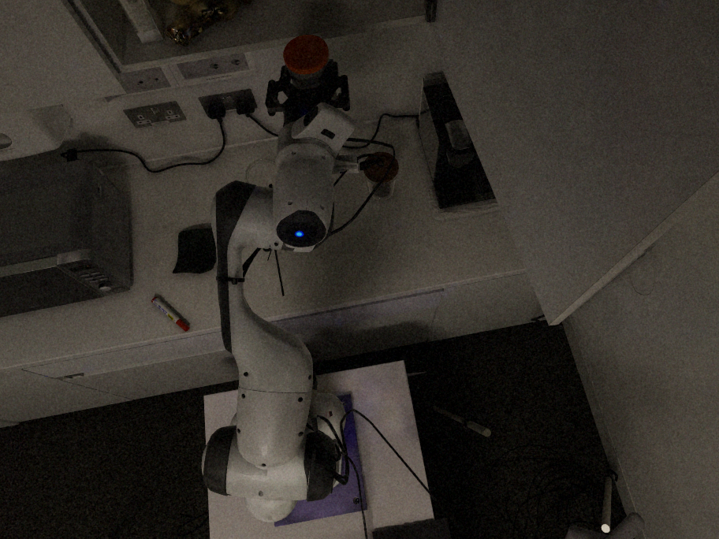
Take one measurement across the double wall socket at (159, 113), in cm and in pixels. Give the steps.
Physical span ≈ 14.4 cm
Endpoints: (129, 119), (181, 110)
Span in pixels = √((181 - 129)² + (119 - 110)²) = 53 px
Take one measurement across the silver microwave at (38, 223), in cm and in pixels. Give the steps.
Physical span ≈ 37.2 cm
Endpoints: (28, 169), (55, 306)
Span in pixels = √((55 - 28)² + (306 - 169)²) = 140 px
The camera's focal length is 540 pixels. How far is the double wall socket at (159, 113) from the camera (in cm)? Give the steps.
Depth = focal length · physical span / span in pixels = 540 · 14.4 / 53 = 146.7 cm
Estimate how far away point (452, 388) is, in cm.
226.5
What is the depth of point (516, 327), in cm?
235.7
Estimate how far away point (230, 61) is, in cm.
138.5
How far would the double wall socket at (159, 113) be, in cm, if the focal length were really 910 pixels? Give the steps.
Depth = focal length · physical span / span in pixels = 910 · 14.4 / 53 = 247.2 cm
